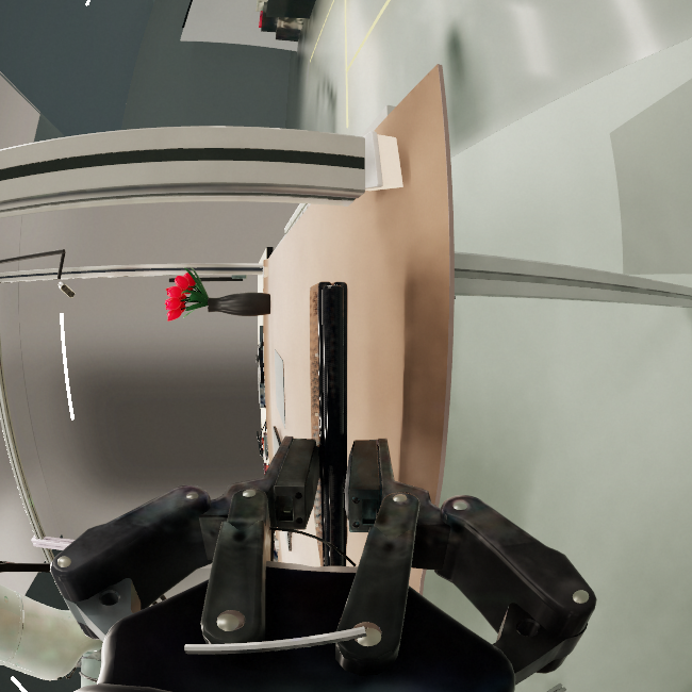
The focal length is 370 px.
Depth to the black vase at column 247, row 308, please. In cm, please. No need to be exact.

110 centimeters from the camera.

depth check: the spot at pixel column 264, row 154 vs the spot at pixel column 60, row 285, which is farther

The spot at pixel column 60, row 285 is farther.

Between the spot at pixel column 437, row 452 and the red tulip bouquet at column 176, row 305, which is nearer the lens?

The spot at pixel column 437, row 452 is closest.

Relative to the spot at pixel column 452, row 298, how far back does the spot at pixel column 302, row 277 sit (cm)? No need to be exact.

38 centimeters farther.

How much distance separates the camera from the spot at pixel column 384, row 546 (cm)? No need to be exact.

About 8 centimeters.

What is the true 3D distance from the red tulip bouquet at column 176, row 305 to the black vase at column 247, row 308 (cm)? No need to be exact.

The distance is about 22 centimeters.

